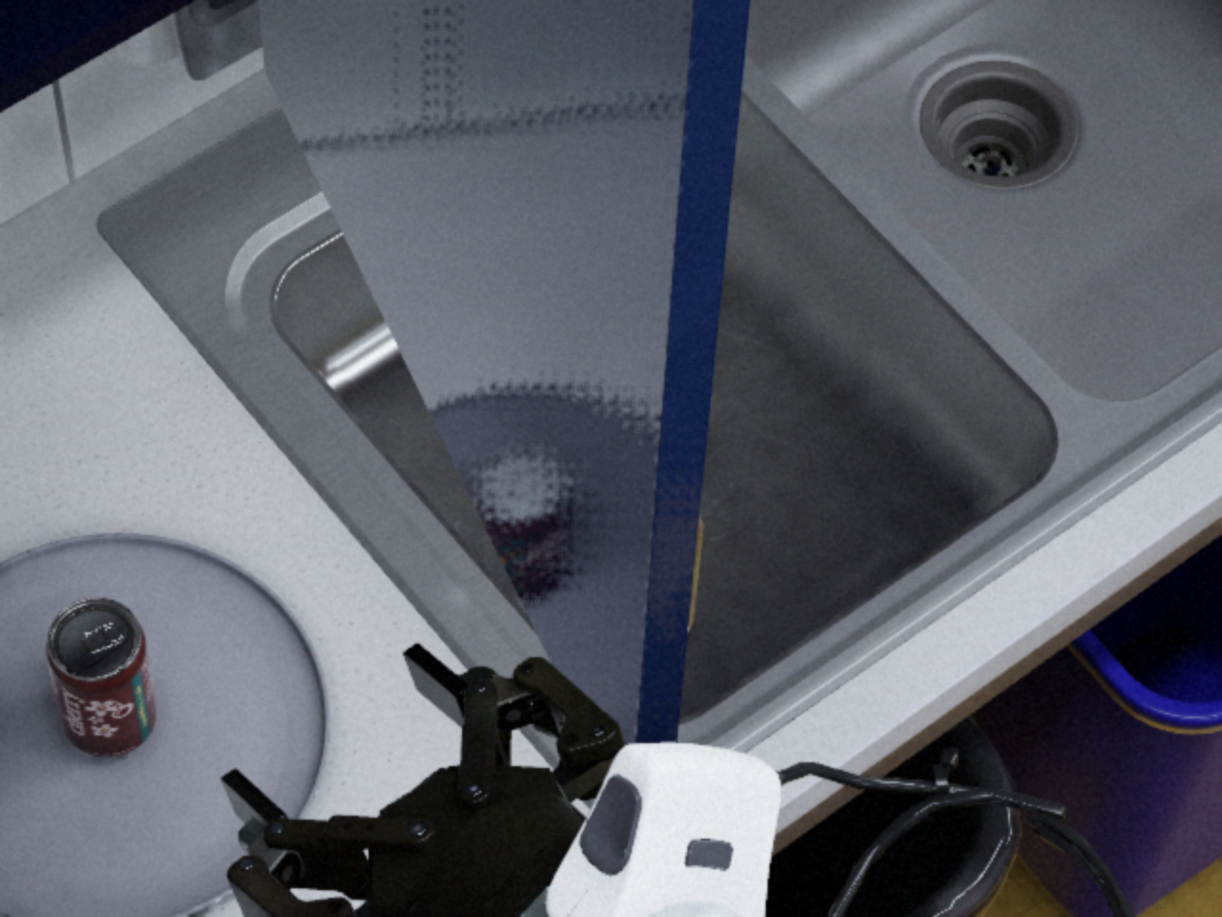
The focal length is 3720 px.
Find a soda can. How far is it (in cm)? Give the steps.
Position in the image: (100, 665)
Edges: (53, 687), (150, 667)
Apparent span = sqrt((150 - 53)**2 + (687 - 667)**2) = 99 px
True span ~ 5.7 cm
Distance from the camera = focal length * true span / apparent span = 3720 * 5.7 / 99 = 214.2 cm
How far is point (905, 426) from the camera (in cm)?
249.7
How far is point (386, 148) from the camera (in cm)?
157.4
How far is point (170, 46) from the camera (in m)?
2.215
